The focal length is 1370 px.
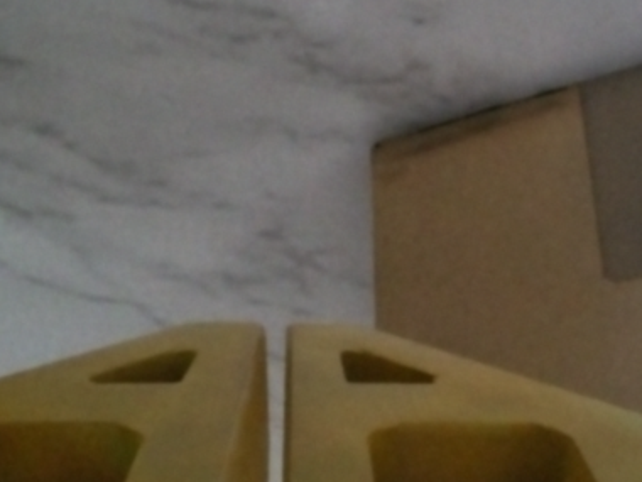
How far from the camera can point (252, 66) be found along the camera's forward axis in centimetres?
25.6

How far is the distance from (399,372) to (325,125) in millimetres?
189

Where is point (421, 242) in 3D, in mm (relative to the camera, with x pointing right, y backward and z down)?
(18, -251, 0)

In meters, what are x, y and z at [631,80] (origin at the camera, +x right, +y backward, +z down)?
(0.057, -0.251, -0.029)

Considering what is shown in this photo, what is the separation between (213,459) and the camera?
0.068 metres

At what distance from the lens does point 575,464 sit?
2.76 inches

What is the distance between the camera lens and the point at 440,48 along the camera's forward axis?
252 mm

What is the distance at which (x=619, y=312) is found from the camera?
0.224 meters

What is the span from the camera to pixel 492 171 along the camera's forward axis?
0.253 m

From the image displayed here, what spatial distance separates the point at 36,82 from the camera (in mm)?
260

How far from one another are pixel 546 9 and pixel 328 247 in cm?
8.1

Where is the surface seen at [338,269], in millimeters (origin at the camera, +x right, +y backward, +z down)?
(4, -308, 6)

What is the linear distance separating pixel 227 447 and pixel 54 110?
0.670ft

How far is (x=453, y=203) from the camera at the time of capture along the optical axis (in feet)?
0.829

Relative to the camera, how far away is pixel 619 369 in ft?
0.716
